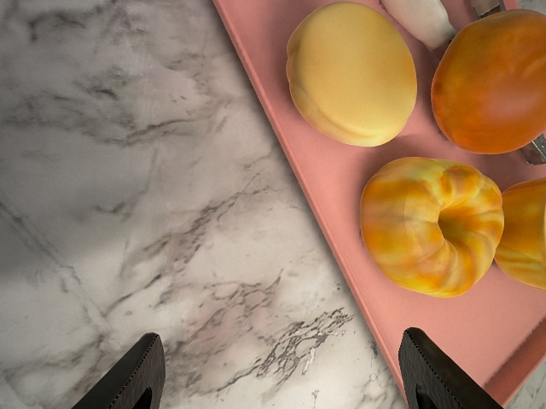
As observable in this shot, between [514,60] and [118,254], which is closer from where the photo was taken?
[118,254]

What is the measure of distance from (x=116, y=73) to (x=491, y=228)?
240 mm

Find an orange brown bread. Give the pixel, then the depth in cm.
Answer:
(502, 55), 19.4 cm

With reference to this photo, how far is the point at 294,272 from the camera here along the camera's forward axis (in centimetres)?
19.4

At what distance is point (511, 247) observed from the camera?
0.226m

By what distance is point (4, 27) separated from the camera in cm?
15.1

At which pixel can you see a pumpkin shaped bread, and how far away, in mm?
[434,250], 184 mm

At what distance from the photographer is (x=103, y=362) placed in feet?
0.502

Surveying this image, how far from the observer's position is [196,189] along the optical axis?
0.581 ft

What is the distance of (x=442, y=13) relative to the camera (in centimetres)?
21.6

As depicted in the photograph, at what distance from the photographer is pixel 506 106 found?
0.202 m

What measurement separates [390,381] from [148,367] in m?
0.183

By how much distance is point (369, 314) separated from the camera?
193 millimetres

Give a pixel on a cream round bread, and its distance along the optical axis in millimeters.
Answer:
(344, 40), 169 millimeters

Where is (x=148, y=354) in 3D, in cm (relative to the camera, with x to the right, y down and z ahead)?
(-3.4, 4.1, 8.7)

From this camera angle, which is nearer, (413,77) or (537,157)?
(413,77)

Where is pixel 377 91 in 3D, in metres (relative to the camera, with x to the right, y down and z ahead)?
(0.057, -0.061, 0.172)

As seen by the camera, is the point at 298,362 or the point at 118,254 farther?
the point at 298,362

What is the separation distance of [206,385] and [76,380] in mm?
61

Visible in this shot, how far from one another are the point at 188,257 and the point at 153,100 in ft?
0.286
